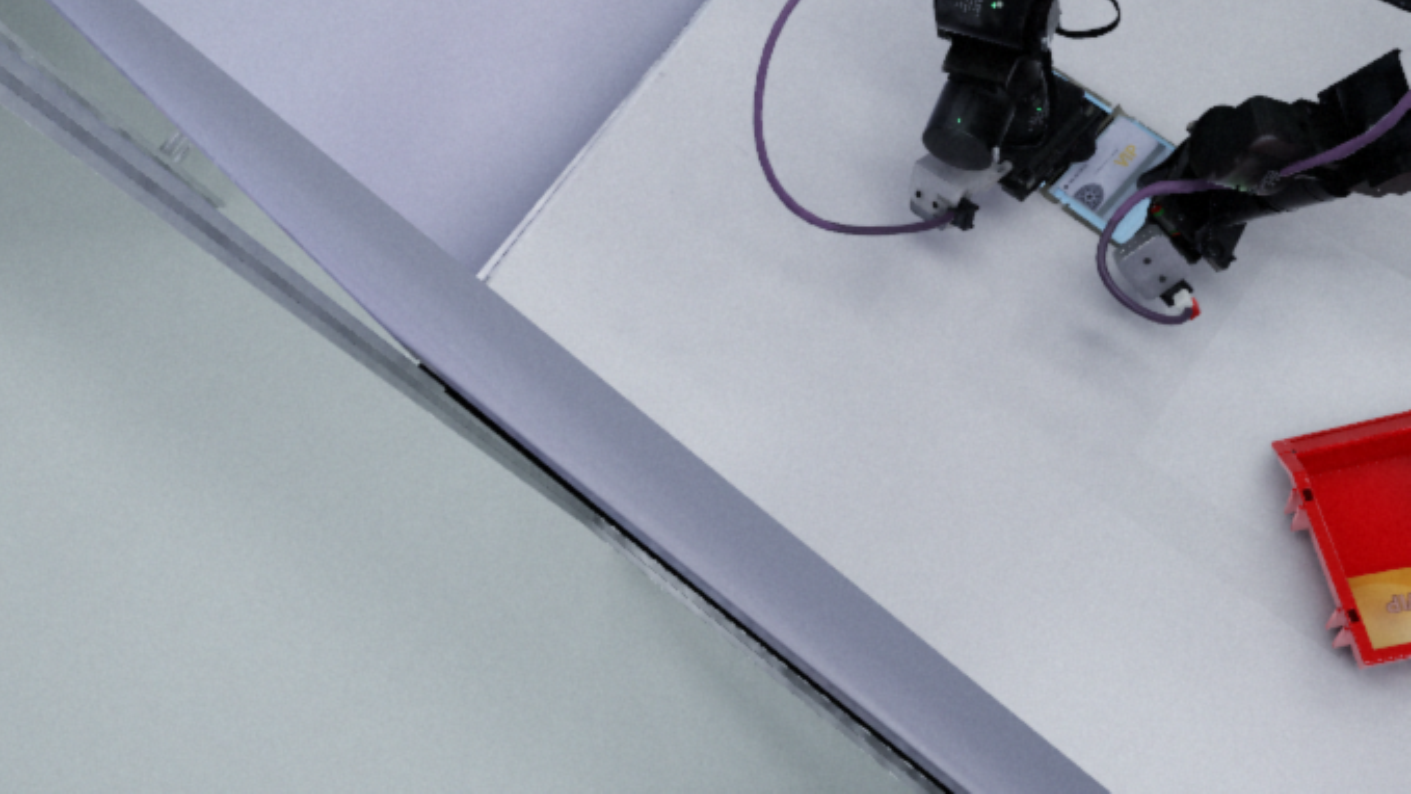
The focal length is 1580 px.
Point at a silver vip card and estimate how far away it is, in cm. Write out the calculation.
Location: (1123, 163)
Edges: (1076, 199), (1141, 129)
Apparent size = sqrt((1141 - 1076)**2 + (199 - 129)**2) = 96 px
Actual size ~ 8.5 cm
Depth = focal length * actual size / apparent size = 1580 * 8.5 / 96 = 139.9 cm
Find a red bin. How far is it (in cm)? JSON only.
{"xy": [1370, 516], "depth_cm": 120.5}
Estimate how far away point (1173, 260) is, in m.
1.190
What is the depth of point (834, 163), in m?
1.461
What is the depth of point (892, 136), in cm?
145.5
